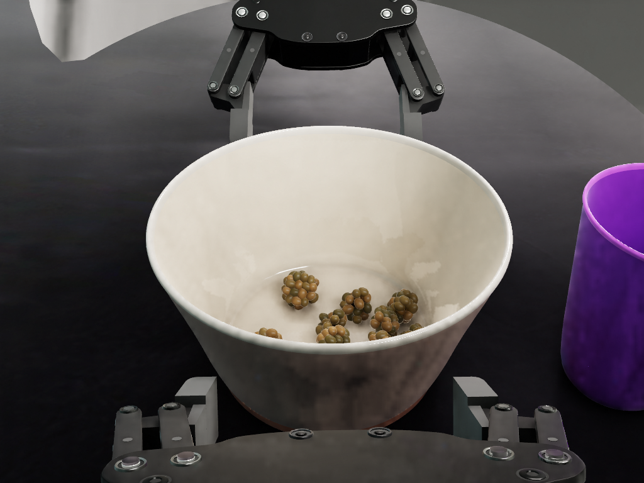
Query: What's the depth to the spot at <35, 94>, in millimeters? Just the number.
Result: 475
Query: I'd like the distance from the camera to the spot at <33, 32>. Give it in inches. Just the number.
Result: 22.4
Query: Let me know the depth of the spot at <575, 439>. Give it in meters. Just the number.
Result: 0.247
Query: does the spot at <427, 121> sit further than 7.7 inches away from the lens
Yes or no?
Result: Yes
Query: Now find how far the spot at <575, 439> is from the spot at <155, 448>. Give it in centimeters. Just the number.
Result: 16.5
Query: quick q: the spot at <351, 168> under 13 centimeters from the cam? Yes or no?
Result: No
